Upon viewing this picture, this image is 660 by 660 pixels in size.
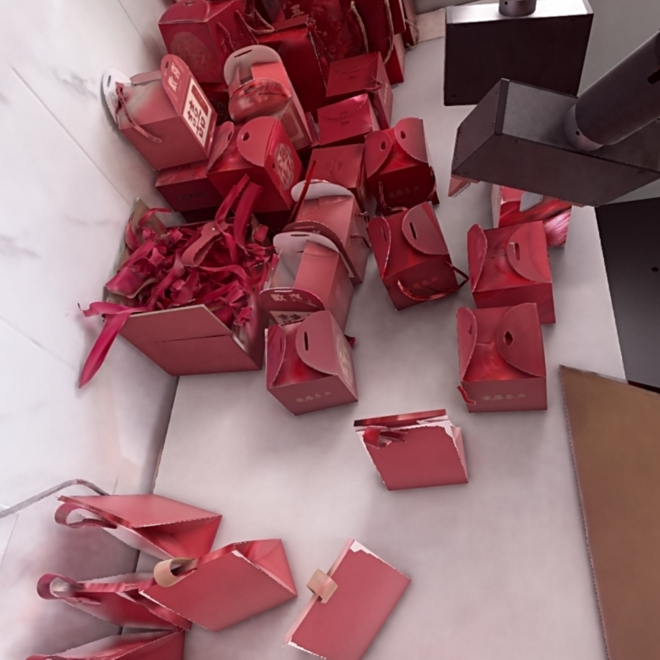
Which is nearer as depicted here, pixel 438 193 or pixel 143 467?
pixel 143 467

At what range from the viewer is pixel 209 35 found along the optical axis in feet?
2.804

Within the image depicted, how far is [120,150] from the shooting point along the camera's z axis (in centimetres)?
82.5

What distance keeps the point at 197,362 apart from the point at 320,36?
0.662 meters

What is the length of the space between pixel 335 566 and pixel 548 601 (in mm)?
232

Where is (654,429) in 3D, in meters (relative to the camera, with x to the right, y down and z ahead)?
(0.347, 0.106, 0.641)

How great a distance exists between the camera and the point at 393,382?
2.522 ft

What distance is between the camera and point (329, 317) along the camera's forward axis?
0.738 metres

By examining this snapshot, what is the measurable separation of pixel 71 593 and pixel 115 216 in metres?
0.464

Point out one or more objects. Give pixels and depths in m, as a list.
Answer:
- plain red bag (139,521): 0.630 m
- brown cardboard (657,488): 0.613 m

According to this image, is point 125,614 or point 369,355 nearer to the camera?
point 125,614

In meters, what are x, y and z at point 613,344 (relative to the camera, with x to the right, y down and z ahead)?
(0.335, 0.017, 0.706)

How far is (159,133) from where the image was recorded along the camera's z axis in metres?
0.819

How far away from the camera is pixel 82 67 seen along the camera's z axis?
0.762 metres

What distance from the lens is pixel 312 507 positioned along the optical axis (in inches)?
28.30

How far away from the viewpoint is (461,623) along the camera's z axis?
2.001 feet

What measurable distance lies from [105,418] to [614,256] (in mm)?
1019

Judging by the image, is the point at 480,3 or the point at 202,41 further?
the point at 480,3
